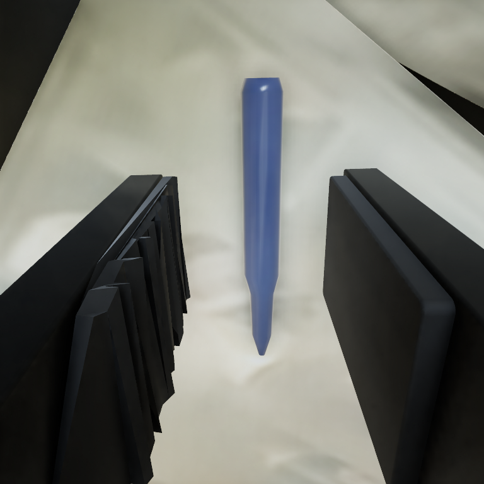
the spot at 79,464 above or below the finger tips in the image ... below
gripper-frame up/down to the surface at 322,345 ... 2 inches down
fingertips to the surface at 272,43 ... 2 inches
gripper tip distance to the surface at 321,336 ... 2 inches
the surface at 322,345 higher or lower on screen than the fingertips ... lower
